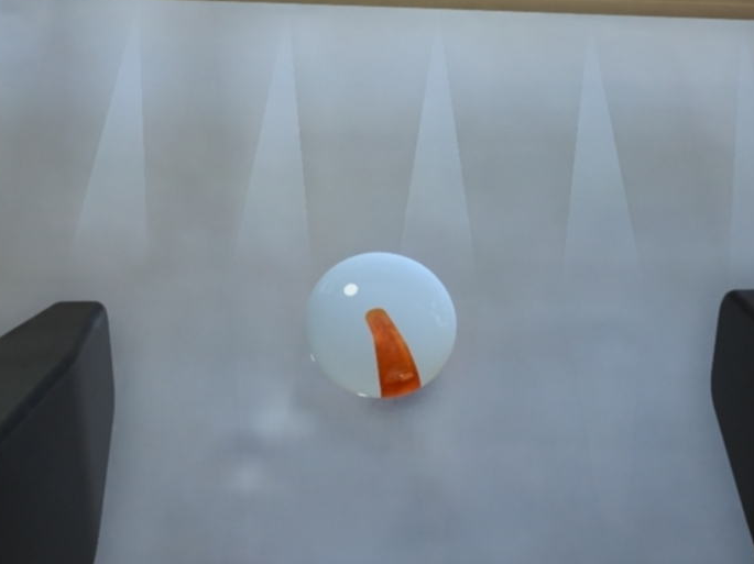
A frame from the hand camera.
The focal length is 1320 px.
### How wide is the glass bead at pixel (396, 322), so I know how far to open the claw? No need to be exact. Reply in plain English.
I'd say 2 cm.

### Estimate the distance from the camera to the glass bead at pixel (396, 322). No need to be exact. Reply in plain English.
Maybe 15 cm.

